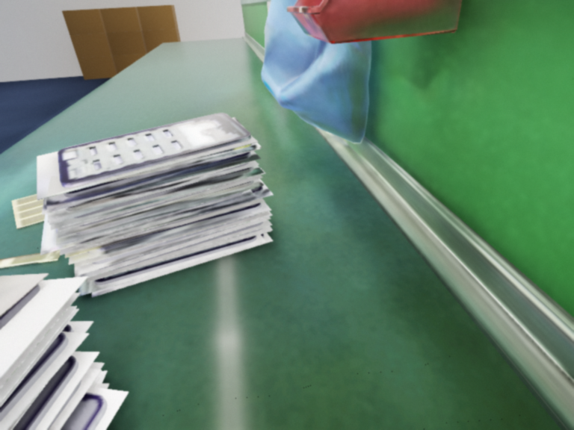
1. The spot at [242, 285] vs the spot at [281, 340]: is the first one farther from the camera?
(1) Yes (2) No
(1) Yes
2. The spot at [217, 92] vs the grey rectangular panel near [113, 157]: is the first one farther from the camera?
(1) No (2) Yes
(2) Yes
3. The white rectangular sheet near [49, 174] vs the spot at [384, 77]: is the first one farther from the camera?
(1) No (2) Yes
(1) No
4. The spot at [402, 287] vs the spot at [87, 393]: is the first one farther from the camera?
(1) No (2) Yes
(2) Yes
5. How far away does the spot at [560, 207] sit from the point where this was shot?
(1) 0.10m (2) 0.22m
(2) 0.22m
